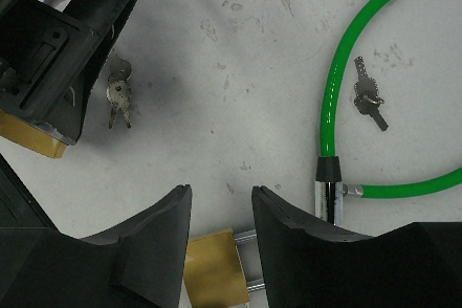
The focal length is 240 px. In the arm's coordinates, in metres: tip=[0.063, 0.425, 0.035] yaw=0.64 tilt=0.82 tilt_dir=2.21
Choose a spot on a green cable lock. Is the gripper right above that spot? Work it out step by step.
Green cable lock: at (326, 203)
Where the gripper would land: (220, 169)
Error right in the picture ≈ 0.092 m
Error up in the picture ≈ -0.029 m
Picture right, in the arm's axes = (cos(yaw), sin(yaw)) = (cos(0.64), sin(0.64)) = (0.802, 0.597)
Picture up, in the arm's axes = (-sin(yaw), cos(yaw)) = (-0.597, 0.802)
Move = error right × picture right + error up × picture up = 0.092 × (0.802, 0.597) + (-0.029) × (-0.597, 0.802) = (0.091, 0.032) m
Goal = tip + move = (0.063, 0.425) + (0.091, 0.032) = (0.154, 0.457) m
Distance to move = √(0.091² + 0.032²) = 0.096 m
Lined up (within 0.02 m)? 0.096 ≥ 0.02, so no
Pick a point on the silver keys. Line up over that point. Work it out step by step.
Silver keys: at (116, 97)
Where the gripper would land: (220, 169)
Error right in the picture ≈ -0.095 m
Error up in the picture ≈ 0.067 m
Picture right, in the arm's axes = (cos(yaw), sin(yaw)) = (cos(0.64), sin(0.64)) = (0.802, 0.597)
Picture up, in the arm's axes = (-sin(yaw), cos(yaw)) = (-0.597, 0.802)
Move = error right × picture right + error up × picture up = -0.095 × (0.802, 0.597) + 0.067 × (-0.597, 0.802) = (-0.116, -0.003) m
Goal = tip + move = (0.063, 0.425) + (-0.116, -0.003) = (-0.053, 0.422) m
Distance to move = √((-0.116)² + (-0.003)²) = 0.116 m
Lined up before the move (within 0.02 m)? 0.116 ≥ 0.02, so no
